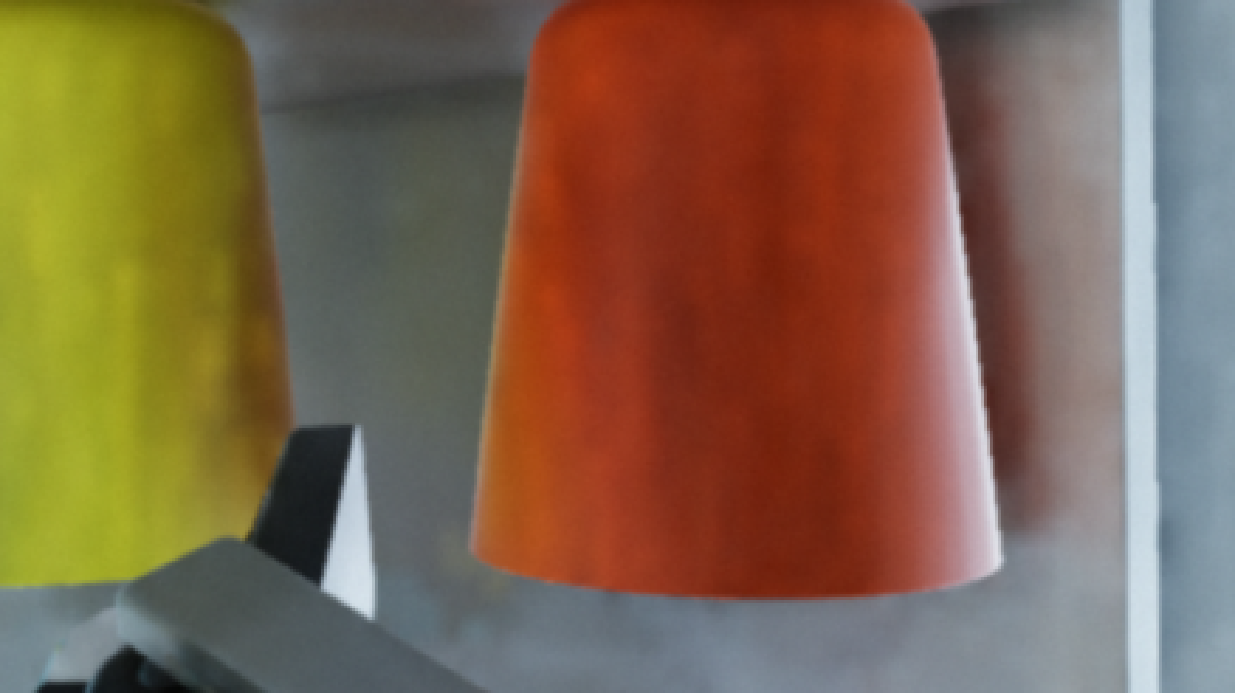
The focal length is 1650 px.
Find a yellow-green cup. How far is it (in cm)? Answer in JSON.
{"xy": [88, 221], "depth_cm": 22.4}
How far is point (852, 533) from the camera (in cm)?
20.9
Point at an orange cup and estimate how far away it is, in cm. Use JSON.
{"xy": [757, 223], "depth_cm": 21.3}
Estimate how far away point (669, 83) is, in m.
0.219
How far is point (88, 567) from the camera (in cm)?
21.8
